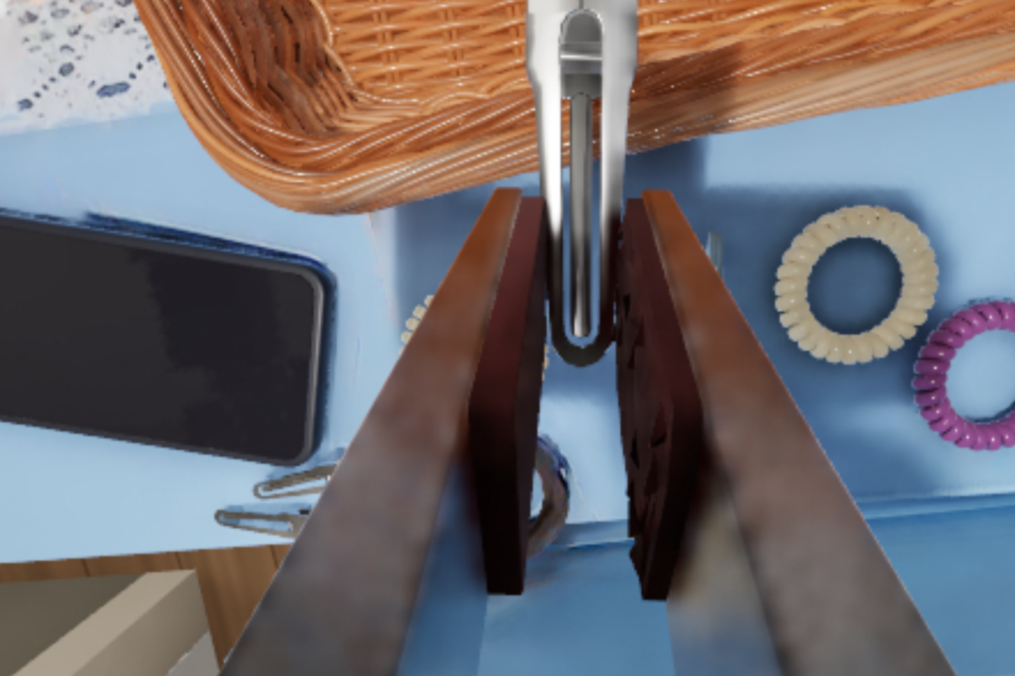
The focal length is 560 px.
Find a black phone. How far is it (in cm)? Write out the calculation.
Location: (137, 317)
Opposite edges: (75, 433), (107, 230)
Apparent size = √((107 − 75)² + (433 − 230)²) = 206 px
Real size ≈ 7.6 cm
Distance = focal length × real size / apparent size = 560 × 7.6 / 206 = 20.7 cm
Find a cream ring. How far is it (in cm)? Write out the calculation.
Location: (926, 273)
Opposite edges: (802, 230), (910, 338)
Apparent size = √((910 − 802)² + (338 − 230)²) = 153 px
Real size ≈ 5.3 cm
Distance = focal length × real size / apparent size = 560 × 5.3 / 153 = 19.4 cm
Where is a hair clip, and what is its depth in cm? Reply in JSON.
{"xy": [289, 513], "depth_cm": 21.4}
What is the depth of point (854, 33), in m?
0.124
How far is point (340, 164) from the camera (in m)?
0.133
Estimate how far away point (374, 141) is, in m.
0.130
